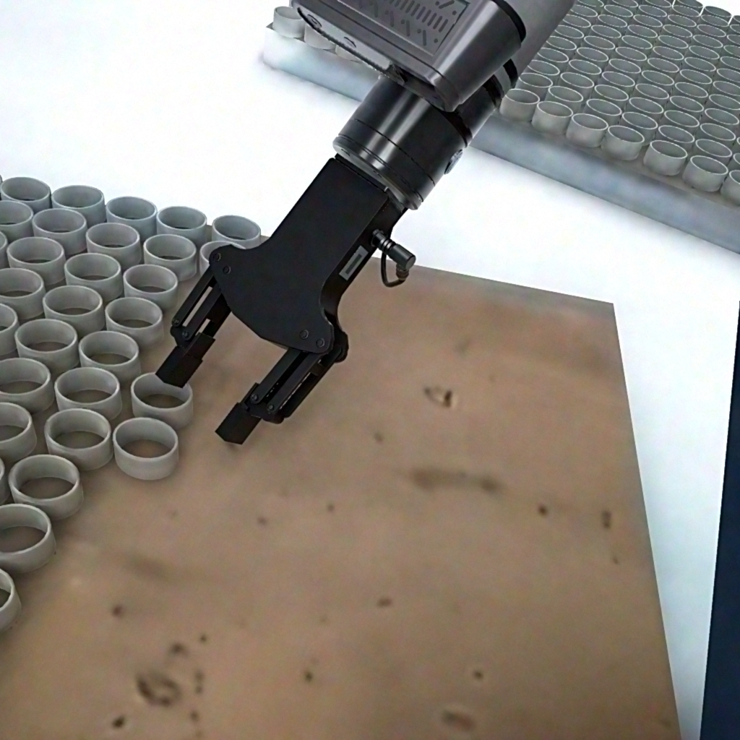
Q1. What width must the gripper clear to close on the grey ring located at x=149, y=428? [m] Tell me briefly.
A1. Just about 0.033 m.

Q2. how far the grey ring located at x=149, y=428 from the ring located at x=29, y=563
[m] Tell me briefly.
A2. Looks like 0.093 m.

Q3. Which is at a greater distance from the camera, the rings located at x=34, y=277 or the ring located at x=29, y=563? Tell me briefly.
A3. The rings.

